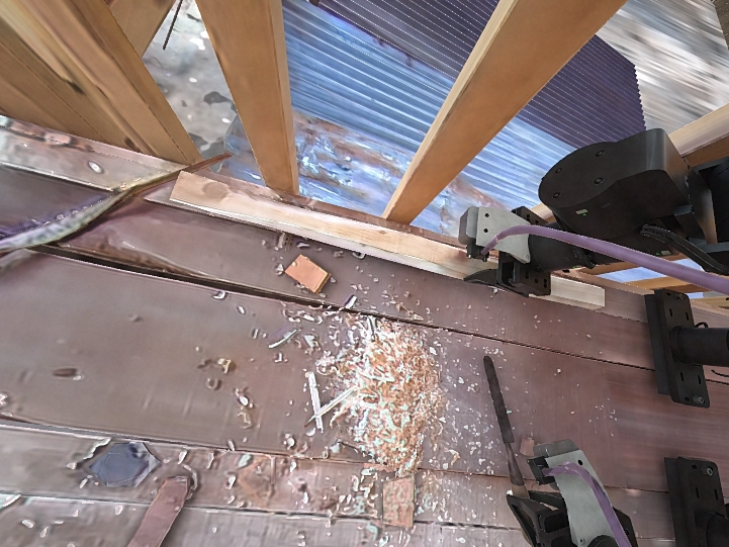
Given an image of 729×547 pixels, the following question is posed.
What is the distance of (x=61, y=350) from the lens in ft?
0.899

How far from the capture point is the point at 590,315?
47.0cm

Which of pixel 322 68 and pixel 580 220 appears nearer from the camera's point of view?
pixel 580 220

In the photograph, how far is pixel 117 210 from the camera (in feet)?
1.037

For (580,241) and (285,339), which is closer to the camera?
(580,241)

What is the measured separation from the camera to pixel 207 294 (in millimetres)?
325

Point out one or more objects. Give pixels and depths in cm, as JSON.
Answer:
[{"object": "reddish wood offcut", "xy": [153, 524], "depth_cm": 25.9}, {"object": "blue-grey hexagonal flake", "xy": [116, 465], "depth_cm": 26.7}]

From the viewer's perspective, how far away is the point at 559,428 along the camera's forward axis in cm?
40.7

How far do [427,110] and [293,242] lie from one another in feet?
4.186

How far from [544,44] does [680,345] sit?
0.576 metres

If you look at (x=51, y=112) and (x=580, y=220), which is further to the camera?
(x=51, y=112)

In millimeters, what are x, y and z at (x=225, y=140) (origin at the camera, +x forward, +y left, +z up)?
(753, 456, 434)

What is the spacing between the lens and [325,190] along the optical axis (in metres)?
0.872

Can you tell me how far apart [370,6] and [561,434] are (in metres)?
1.934

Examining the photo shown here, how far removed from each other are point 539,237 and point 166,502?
0.521m

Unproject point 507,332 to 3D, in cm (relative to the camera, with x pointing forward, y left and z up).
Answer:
(42.1, -24.0, -10.0)

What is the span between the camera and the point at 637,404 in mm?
454

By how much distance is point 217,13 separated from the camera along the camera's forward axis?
16.9 cm
